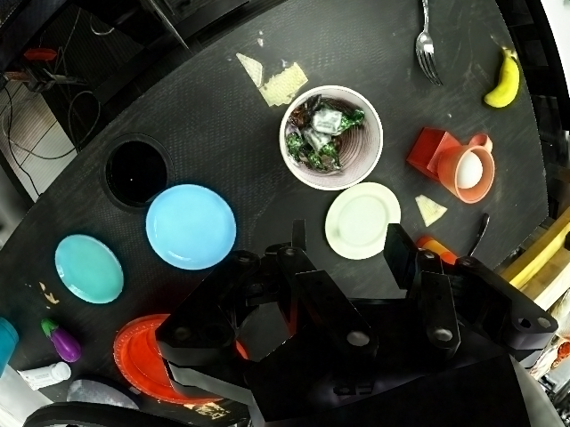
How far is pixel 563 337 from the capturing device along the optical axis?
0.415 meters

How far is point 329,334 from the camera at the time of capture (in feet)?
0.242

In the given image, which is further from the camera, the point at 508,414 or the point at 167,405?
the point at 167,405

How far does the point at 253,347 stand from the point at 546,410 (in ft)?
1.324

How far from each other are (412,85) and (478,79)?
112mm

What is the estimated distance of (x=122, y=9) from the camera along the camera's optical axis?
41.0cm

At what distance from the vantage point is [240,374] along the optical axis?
0.239 ft

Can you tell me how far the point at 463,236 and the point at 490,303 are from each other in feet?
1.103

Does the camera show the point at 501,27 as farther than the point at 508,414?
Yes

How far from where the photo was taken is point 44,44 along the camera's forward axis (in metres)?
0.738

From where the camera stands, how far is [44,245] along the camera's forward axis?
29.0 centimetres

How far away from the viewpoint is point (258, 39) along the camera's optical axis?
258 mm

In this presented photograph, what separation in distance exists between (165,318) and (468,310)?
0.942 feet

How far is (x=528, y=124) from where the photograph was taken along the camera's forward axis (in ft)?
1.105

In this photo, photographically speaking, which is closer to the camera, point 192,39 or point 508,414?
point 508,414

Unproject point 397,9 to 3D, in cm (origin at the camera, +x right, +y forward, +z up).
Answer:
(12.8, 26.1, 23.1)

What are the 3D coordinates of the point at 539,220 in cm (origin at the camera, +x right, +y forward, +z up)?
(47.5, 40.8, -1.2)
